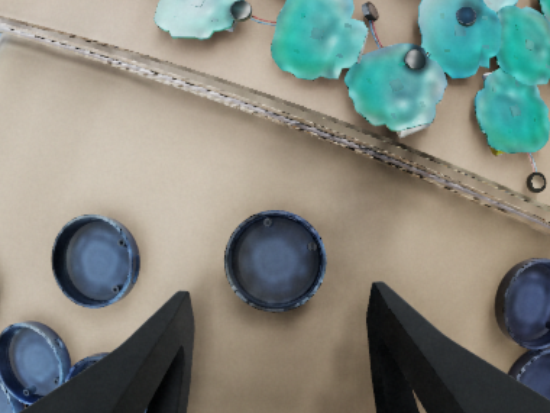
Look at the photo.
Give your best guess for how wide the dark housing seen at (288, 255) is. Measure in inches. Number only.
1.2
